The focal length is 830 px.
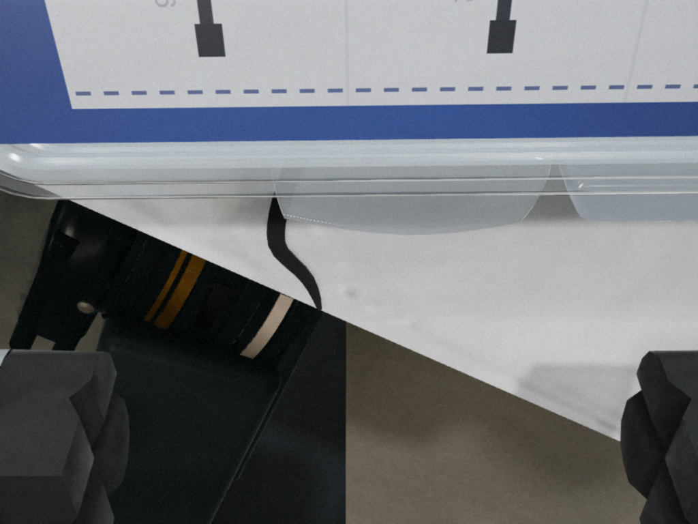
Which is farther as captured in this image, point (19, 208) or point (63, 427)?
point (19, 208)

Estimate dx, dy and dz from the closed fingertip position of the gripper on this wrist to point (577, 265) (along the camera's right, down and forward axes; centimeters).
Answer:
(2.5, -1.3, 1.0)

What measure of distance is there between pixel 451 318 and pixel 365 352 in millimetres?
1070

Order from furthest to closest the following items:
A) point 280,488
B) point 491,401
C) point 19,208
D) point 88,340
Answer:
point 491,401 > point 88,340 > point 19,208 > point 280,488

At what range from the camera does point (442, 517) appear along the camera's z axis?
1.439 meters

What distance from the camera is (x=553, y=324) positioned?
11.0 centimetres

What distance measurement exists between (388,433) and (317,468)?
0.561m

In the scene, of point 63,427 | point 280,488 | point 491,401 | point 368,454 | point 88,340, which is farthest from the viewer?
point 368,454

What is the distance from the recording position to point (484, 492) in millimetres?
1392

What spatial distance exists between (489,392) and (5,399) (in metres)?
1.187

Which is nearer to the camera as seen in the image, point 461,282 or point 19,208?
point 461,282

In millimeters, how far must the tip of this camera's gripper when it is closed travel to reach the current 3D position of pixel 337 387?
744

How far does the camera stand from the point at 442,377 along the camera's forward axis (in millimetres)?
1207

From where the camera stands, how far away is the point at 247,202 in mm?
97

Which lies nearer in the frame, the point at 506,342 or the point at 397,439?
the point at 506,342

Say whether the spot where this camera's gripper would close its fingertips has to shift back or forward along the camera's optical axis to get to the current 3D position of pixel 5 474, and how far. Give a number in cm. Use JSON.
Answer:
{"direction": "back", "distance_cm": 2.0}

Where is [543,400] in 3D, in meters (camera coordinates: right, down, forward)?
(0.028, 0.020, 0.120)

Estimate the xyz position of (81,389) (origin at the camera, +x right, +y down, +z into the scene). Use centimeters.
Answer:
(-2.6, 1.3, 8.1)

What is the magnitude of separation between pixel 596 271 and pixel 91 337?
44.23 inches

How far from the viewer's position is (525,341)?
0.112 metres

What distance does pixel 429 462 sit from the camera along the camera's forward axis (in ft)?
4.388

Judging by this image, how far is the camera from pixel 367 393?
1.229 m

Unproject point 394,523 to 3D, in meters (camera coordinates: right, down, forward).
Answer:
(0.079, 0.457, 1.451)

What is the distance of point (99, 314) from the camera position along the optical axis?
112.4 cm

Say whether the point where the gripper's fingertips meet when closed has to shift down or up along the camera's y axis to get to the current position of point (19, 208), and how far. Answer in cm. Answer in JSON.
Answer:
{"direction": "up", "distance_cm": 7.8}

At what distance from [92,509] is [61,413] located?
0.011 m

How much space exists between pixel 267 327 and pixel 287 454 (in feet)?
1.358
